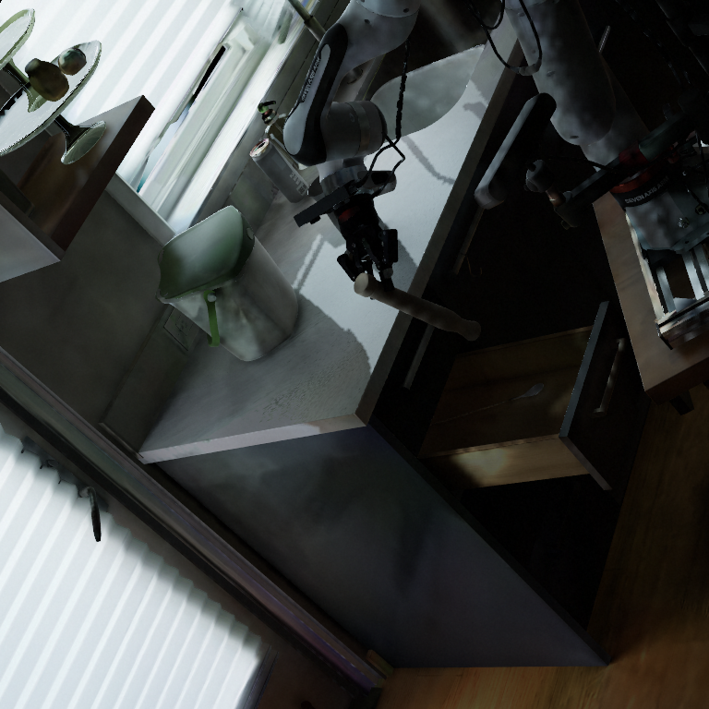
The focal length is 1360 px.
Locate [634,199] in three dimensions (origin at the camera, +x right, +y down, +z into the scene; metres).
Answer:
(0.481, -0.265, 2.330)

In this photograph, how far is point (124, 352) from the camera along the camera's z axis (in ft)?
9.438

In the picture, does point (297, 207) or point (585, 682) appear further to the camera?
point (297, 207)

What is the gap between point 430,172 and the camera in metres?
2.841

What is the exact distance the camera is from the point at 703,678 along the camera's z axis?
2.721 m

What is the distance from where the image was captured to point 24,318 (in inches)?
106.63

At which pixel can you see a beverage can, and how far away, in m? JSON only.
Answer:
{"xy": [293, 191], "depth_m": 3.130}

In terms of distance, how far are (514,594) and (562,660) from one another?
0.880 ft

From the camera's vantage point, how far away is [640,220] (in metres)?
2.365

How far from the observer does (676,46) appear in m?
3.584

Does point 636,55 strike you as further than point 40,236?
Yes

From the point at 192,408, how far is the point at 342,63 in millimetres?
902

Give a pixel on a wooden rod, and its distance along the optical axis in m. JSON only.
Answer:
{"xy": [396, 300], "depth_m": 2.404}

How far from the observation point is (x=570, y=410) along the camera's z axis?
2.369m

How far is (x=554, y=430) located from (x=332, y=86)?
0.774 meters

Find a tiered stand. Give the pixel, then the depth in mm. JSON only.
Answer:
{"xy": [83, 137], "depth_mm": 2602}

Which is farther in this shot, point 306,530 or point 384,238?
point 306,530

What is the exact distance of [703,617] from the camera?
2822 millimetres

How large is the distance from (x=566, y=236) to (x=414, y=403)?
697mm

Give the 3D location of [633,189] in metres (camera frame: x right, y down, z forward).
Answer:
(0.476, -0.281, 2.316)

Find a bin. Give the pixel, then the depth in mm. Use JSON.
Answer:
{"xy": [232, 314], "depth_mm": 2677}
